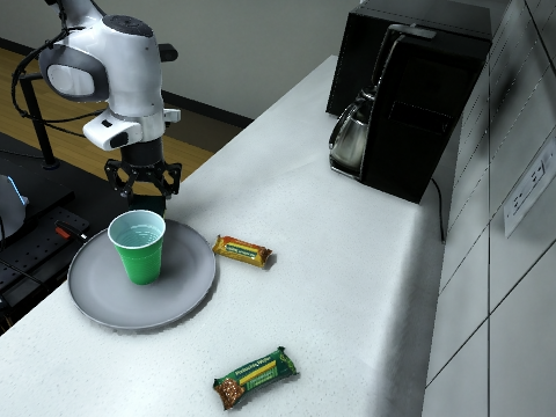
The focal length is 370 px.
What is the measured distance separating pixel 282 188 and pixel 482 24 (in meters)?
0.810

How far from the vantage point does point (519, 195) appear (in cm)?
51.7

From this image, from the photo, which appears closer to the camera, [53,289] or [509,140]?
[509,140]

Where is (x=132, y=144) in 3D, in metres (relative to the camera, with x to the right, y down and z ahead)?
(-0.247, -0.109, 0.616)

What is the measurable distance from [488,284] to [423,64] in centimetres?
48.9

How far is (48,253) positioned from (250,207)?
1.494ft

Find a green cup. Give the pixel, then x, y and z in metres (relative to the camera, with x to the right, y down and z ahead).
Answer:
(132, 243), at (-0.268, 0.065, 0.669)

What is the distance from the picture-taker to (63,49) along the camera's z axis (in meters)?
0.517

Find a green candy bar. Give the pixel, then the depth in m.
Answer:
(239, 383), 0.540 m

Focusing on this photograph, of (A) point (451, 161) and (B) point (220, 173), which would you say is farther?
(A) point (451, 161)

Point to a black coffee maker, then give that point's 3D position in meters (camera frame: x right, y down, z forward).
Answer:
(431,80), at (0.323, -0.270, 0.804)

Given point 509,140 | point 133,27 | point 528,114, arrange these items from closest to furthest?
point 133,27 → point 528,114 → point 509,140

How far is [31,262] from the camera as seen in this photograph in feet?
2.473

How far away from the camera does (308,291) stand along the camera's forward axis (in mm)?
717

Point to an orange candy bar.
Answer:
[239, 253]

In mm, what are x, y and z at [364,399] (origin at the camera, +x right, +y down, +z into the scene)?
(131, 291, 577)

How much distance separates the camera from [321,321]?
2.199ft

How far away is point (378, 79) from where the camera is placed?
0.924 metres

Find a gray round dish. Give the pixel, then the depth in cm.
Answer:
(151, 308), 63.2 cm

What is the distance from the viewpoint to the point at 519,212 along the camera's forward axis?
498mm

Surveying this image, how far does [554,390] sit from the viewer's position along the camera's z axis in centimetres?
29.6

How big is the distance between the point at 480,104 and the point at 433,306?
732mm
